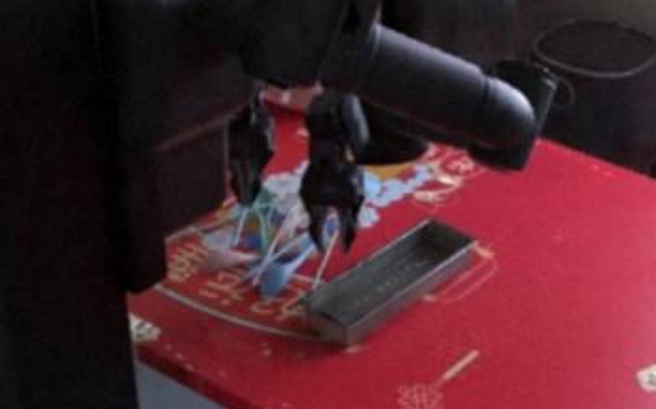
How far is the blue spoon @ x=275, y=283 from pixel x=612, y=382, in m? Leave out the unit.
0.50
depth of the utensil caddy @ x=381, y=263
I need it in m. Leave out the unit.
2.28
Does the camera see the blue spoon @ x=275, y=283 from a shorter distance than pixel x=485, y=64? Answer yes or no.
Yes
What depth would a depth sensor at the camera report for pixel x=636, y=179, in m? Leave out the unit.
2.50
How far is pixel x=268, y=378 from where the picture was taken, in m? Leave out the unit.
2.09
